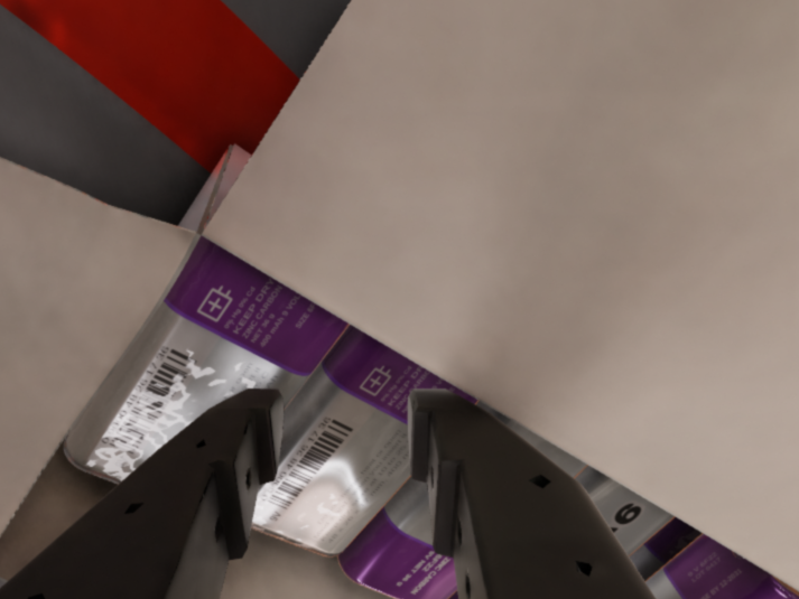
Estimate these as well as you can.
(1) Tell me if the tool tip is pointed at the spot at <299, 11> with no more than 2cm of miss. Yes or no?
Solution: No.
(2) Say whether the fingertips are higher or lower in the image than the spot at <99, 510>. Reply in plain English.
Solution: The fingertips are higher in the image.
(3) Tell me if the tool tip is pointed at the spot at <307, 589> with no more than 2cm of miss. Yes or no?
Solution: No.
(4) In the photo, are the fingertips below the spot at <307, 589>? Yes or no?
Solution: No.
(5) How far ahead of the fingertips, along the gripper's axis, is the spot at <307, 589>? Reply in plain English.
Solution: 0.5cm along the approach axis.
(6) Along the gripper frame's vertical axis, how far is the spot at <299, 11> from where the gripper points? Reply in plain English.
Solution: Move the gripper 4.6cm up.
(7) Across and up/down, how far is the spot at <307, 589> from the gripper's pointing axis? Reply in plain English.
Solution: It's 1.6cm left and 4.5cm down.
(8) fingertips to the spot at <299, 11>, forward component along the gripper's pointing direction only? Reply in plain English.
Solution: 2.6cm in the pointing direction.
